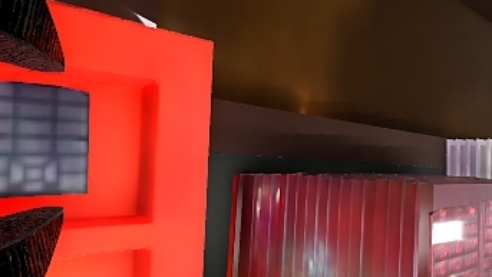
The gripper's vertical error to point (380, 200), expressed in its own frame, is 30 mm down.
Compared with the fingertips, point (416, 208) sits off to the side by 159 mm right.
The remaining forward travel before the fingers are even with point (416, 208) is 24 mm.
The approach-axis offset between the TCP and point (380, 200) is 38 mm.
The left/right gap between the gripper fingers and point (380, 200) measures 146 mm right.
